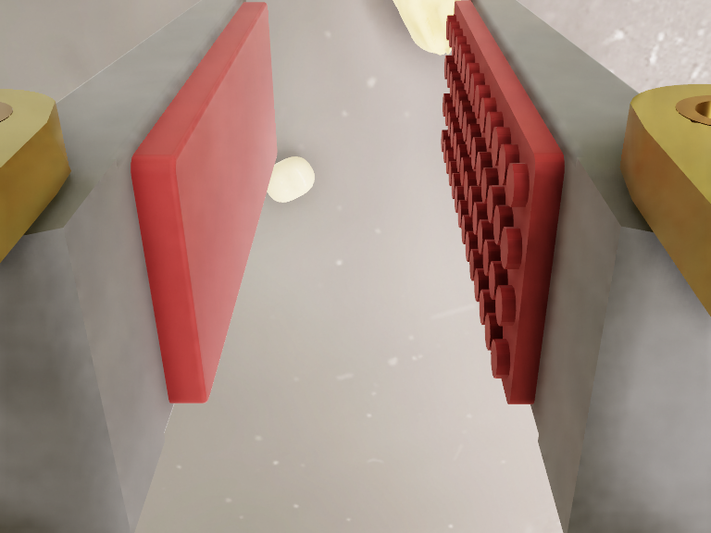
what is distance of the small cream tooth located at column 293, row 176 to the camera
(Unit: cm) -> 14.4 centimeters.
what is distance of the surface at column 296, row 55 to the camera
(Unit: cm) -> 13.9 centimeters.
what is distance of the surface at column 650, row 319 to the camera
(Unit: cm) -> 4.2 centimeters.
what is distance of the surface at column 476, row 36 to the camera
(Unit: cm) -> 8.2 centimeters.
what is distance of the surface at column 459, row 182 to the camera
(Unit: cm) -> 9.2 centimeters.
